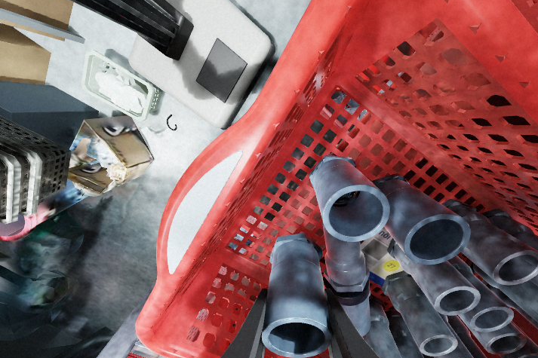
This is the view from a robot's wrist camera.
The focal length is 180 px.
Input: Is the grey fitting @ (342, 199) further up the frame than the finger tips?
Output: Yes.
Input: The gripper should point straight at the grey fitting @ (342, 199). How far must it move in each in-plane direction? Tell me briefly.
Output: About 3.6 cm right and 4.0 cm up.
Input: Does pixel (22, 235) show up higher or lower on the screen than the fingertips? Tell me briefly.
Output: In the image, pixel (22, 235) appears higher than the fingertips.
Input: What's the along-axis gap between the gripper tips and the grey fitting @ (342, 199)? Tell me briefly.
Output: 4.6 cm along the approach axis.
